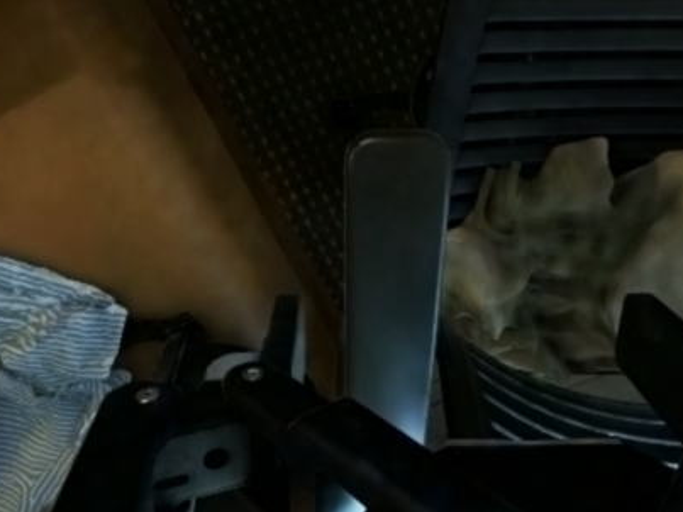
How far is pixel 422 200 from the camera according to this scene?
291 millimetres

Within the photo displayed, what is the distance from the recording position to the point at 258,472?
11.5 cm

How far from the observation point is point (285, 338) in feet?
0.43

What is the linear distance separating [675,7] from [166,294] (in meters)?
0.54

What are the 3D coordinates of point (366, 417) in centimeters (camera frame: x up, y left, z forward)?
(-2.5, -0.4, 9.3)

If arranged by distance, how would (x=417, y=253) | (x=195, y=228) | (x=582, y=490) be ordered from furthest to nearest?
(x=195, y=228)
(x=417, y=253)
(x=582, y=490)

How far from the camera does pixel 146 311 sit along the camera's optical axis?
60.8 centimetres

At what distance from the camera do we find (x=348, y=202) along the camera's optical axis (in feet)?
0.96

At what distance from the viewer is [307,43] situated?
904 mm

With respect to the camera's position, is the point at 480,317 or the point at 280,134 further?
the point at 280,134

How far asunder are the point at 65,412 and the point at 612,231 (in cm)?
56.8

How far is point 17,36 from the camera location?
0.54 meters

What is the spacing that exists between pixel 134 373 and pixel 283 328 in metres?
0.56

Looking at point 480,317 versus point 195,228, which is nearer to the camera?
point 480,317

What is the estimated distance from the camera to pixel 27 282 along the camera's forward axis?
1.908ft

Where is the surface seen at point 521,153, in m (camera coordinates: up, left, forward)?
(0.098, -0.172, 0.558)

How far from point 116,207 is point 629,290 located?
18.76 inches
